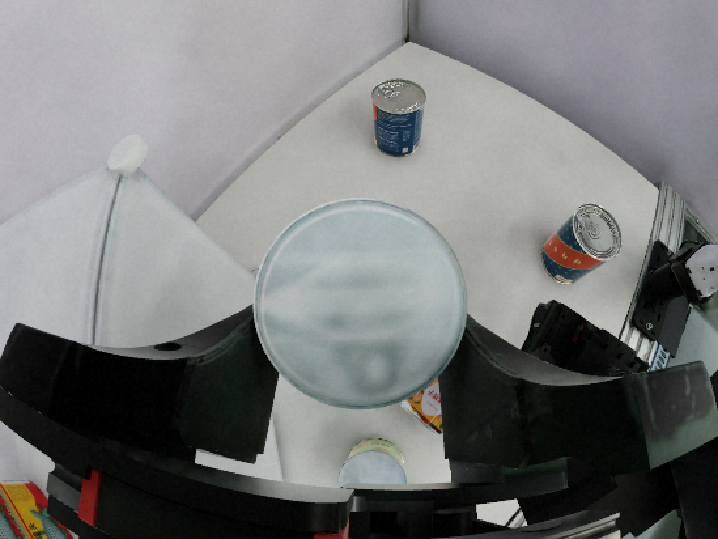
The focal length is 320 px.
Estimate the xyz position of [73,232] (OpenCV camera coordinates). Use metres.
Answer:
(-0.223, -0.027, 0.182)

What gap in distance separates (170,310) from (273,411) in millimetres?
249

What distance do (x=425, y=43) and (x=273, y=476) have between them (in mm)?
984

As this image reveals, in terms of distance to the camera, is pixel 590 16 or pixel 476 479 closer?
pixel 476 479

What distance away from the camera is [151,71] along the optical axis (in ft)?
1.051

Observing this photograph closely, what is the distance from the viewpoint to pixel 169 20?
0.286 m

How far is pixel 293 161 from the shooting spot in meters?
0.556

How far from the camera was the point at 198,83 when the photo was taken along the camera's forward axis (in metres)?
0.398

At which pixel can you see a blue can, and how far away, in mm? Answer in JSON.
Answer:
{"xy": [597, 243], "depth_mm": 348}

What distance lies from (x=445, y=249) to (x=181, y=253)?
0.819ft

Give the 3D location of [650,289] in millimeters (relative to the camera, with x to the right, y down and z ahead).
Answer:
(507, 39, 398)

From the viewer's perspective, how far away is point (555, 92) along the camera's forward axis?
564 millimetres

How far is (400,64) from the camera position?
0.635 m

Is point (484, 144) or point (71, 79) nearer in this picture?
point (71, 79)

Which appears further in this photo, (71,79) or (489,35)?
(489,35)

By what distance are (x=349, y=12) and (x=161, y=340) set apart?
67.9 cm

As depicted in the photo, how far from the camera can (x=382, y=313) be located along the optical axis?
0.097 metres

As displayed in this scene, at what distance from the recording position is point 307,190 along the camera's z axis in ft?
1.742
